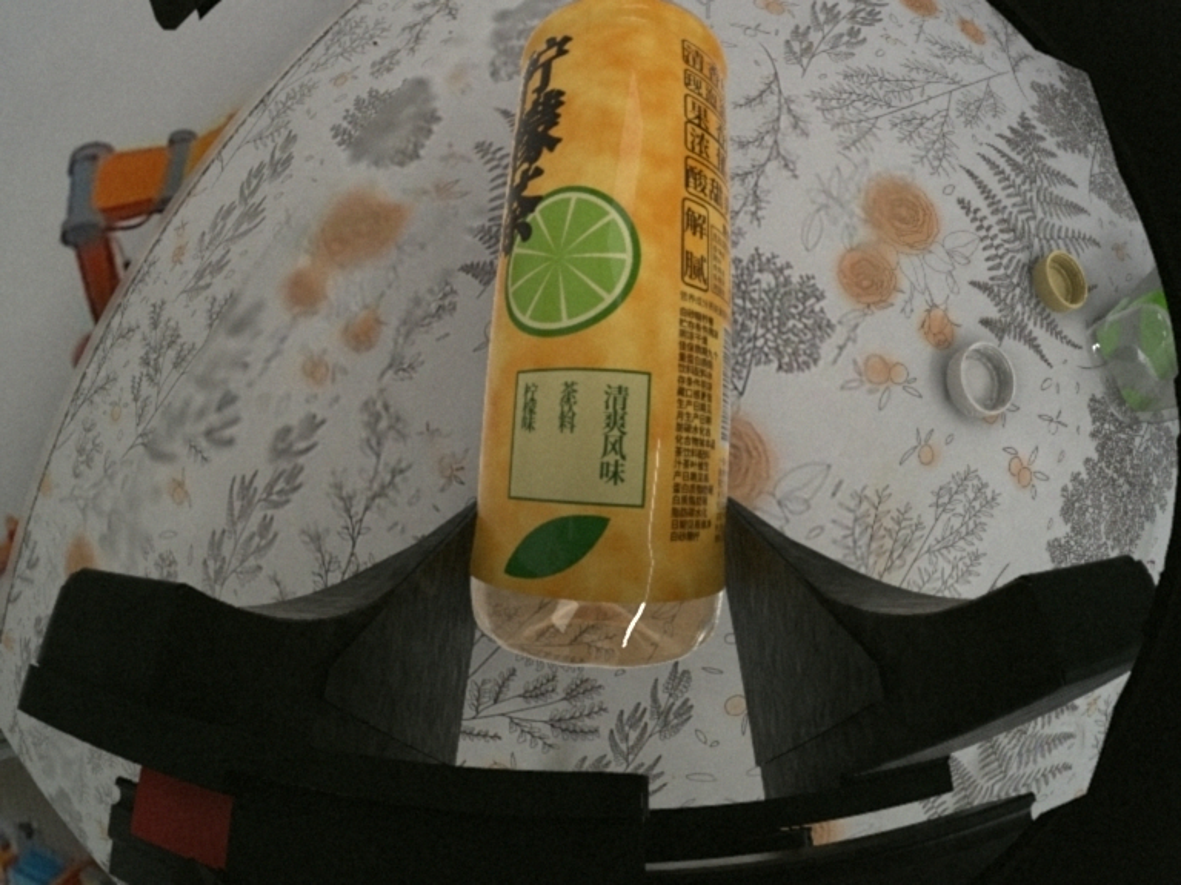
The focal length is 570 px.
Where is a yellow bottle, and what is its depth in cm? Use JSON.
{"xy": [625, 211], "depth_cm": 11.4}
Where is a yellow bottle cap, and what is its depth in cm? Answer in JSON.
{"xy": [1057, 277], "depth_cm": 21.3}
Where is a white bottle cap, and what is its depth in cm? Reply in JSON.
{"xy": [984, 380], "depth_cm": 21.2}
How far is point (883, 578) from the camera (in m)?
0.210
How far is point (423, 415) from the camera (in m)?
0.228
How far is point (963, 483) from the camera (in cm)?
21.1
